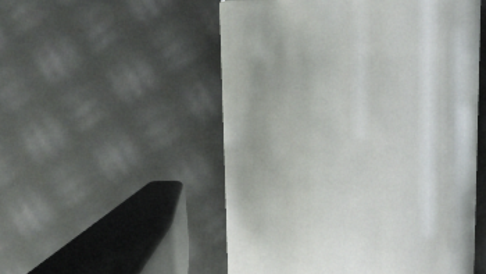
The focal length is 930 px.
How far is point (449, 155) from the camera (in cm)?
10.9
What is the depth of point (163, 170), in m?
0.141
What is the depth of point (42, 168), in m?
0.142
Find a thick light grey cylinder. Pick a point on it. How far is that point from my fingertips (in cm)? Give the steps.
Where the fingertips would meet: at (362, 218), depth ≈ 11.2 cm
Thick light grey cylinder: at (353, 263), depth ≈ 10.8 cm
Ahead = object depth − fingertip depth = 10.8 − 11.2 = -0.4 cm
Right of the fingertips ≈ -0.2 cm
Down from the fingertips ≈ 0.5 cm
Straight-line distance = √(ahead² + right² + down²) = √((-0.4)² + (-0.2)² + 0.5²) = 0.7 cm
